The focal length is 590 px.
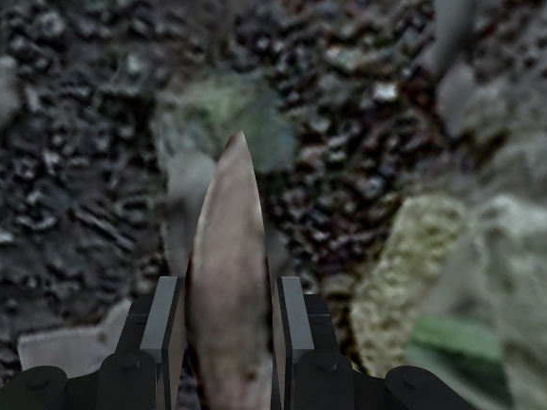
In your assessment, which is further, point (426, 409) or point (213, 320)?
point (213, 320)

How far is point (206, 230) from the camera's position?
0.527 feet

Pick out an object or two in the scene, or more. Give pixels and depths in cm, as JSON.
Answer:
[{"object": "brown leaf", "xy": [215, 270], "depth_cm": 16.6}]

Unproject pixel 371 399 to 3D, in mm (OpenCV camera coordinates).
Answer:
(21, 42, 128)

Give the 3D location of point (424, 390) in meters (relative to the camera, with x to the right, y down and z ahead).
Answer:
(0.031, 0.038, 0.123)

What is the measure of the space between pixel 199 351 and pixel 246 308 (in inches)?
0.75

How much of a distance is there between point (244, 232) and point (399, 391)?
6.2 cm

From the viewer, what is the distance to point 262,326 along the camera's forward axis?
0.178 metres

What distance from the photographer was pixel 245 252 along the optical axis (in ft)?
0.550

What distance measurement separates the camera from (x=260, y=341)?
17.9cm

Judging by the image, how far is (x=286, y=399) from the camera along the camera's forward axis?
142 mm

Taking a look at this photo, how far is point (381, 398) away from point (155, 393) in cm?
4.8

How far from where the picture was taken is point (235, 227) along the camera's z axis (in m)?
0.163

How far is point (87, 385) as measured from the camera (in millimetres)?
128

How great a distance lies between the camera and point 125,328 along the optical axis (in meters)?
0.149

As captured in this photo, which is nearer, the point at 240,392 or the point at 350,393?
the point at 350,393

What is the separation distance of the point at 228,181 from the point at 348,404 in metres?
0.066

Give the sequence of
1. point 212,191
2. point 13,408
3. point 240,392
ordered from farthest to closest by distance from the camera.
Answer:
point 240,392 → point 212,191 → point 13,408
